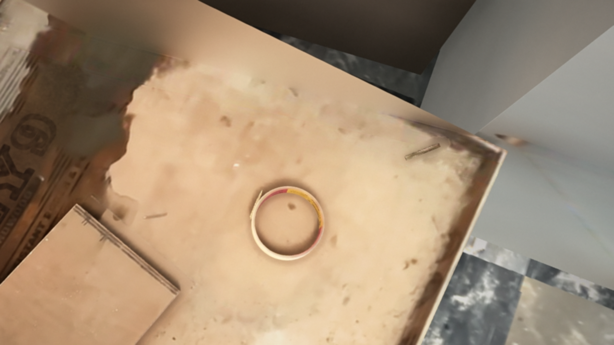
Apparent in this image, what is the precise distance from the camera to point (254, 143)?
837 mm

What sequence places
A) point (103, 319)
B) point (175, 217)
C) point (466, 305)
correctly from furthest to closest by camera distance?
1. point (466, 305)
2. point (175, 217)
3. point (103, 319)

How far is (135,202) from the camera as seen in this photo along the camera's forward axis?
0.807 m

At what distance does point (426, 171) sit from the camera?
0.850m

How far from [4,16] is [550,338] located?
1.198m

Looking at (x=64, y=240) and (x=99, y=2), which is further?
(x=99, y=2)

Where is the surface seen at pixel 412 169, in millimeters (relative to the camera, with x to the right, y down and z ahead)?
(133, -3, 849)

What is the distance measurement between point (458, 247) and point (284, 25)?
78.9cm

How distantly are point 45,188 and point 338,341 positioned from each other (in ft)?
1.285

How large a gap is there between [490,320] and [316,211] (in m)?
0.754

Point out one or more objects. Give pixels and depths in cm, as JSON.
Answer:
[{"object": "masking tape roll", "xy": [309, 198], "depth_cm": 81.1}]

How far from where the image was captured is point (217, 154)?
82.9 cm

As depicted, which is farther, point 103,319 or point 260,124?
point 260,124

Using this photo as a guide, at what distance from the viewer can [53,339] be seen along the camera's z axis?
2.456 feet

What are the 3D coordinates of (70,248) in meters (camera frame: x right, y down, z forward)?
(-0.270, 0.087, 0.771)

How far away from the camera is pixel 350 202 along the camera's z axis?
0.832 m

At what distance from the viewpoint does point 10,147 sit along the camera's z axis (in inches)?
31.76

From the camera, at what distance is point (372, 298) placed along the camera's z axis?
0.810m
